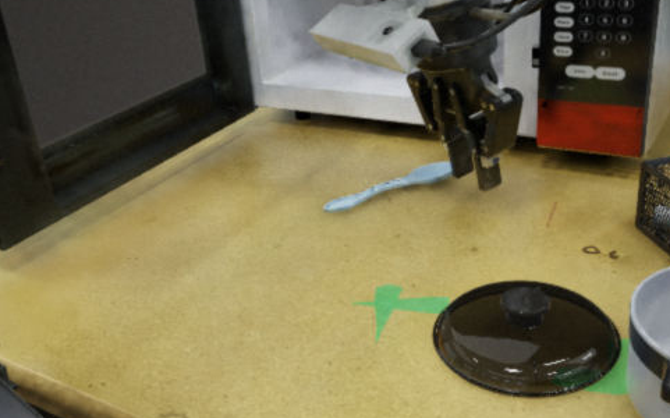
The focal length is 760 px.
the camera and the dark pot lid near (566, 329) less than 73cm apart? Yep
the camera and the point at (355, 22) less than 80cm apart? Yep
the camera and the point at (488, 194) less than 40cm apart? Nope
the camera and the point at (399, 240) less than 100cm apart? Yep
the camera and the point at (521, 138) less than 40cm apart? Nope
